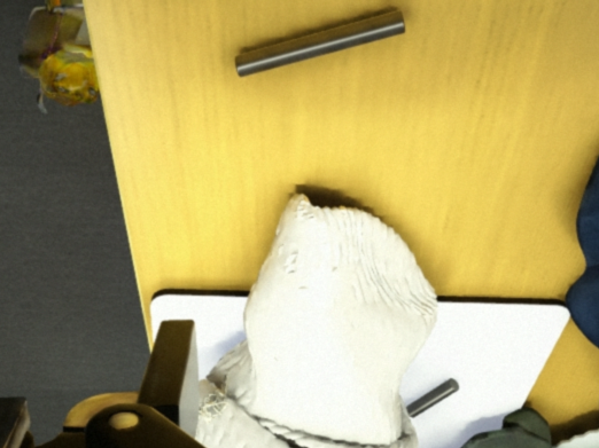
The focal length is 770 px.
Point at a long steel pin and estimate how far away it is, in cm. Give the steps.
Pixel: (363, 28)
Edge pixels: (235, 67), (403, 21)
Apparent size = sqrt((403 - 235)^2 + (67 - 21)^2) = 174 px
Real size ≈ 5.8 cm
Depth = focal length * real size / apparent size = 770 * 5.8 / 174 = 25.7 cm
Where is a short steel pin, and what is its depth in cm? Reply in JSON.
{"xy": [422, 402], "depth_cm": 41.3}
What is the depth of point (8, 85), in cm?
116.2
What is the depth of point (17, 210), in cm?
134.9
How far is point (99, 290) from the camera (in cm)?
149.9
